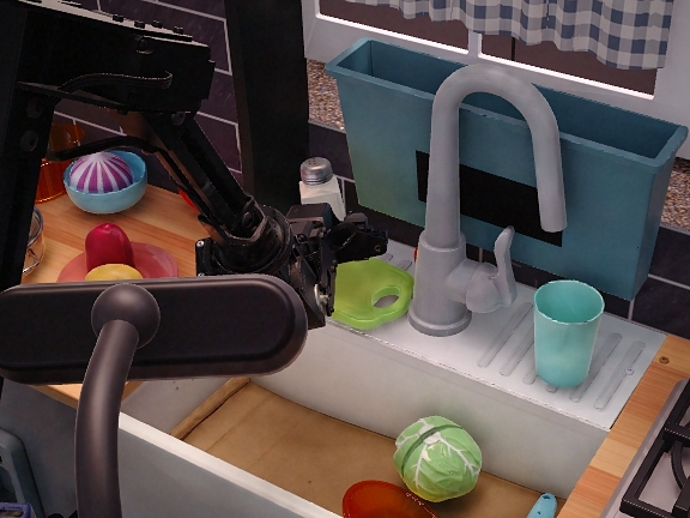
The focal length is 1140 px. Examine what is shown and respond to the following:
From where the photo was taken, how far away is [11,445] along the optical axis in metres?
0.927

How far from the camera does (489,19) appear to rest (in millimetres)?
776

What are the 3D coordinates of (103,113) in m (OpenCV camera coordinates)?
(-0.217, -0.131, 1.024)

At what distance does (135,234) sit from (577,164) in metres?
0.406

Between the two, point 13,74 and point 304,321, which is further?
point 13,74

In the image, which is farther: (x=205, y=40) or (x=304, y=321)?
(x=205, y=40)

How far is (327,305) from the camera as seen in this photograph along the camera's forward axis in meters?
0.711

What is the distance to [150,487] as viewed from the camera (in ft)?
2.741

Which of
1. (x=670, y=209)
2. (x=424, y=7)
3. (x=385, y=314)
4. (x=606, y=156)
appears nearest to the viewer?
(x=606, y=156)

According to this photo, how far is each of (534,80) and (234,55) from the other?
8.59 inches

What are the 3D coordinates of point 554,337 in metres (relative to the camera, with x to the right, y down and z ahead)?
(0.144, 0.054, 0.782)

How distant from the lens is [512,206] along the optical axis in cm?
81.6

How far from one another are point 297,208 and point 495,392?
19.4 centimetres

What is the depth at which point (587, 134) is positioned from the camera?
79.6cm

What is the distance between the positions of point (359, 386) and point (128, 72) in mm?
490

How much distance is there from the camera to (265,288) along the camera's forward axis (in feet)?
1.038

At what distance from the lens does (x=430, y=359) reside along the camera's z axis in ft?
2.763

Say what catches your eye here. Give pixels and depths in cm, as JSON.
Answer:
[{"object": "teal cup", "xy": [566, 309], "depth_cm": 82.0}, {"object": "tap lever", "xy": [484, 295], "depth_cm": 82.3}, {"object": "green cabbage", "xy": [413, 432], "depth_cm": 82.7}, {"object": "tap spout", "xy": [533, 109], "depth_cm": 72.2}]
